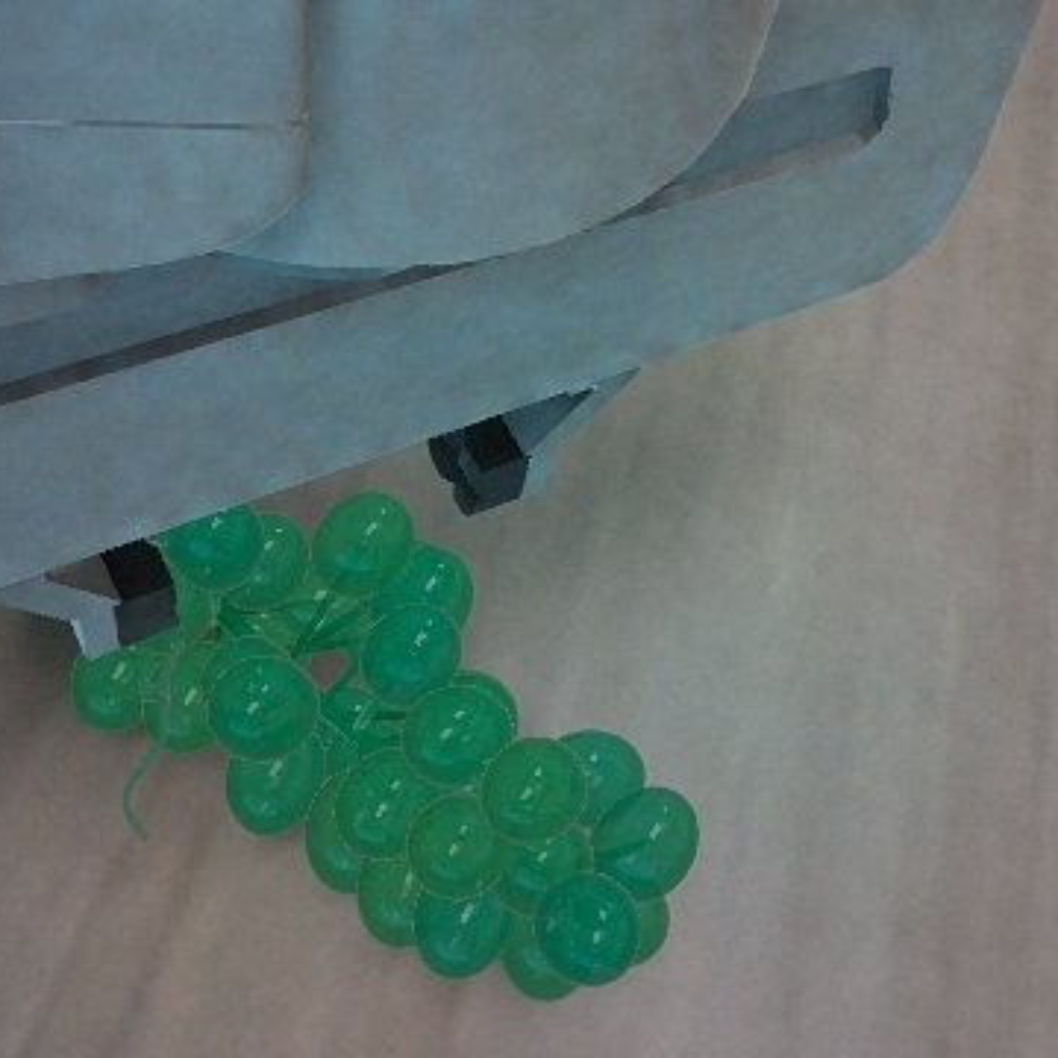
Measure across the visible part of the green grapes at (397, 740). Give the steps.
True span ≈ 5.8 cm
Opposite edges: (329, 888), (473, 579)
Span in the image = √((473 − 329)² + (888 − 579)²) = 341 px
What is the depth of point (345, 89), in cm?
10.8
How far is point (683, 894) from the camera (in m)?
0.298
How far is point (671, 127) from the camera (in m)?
0.129
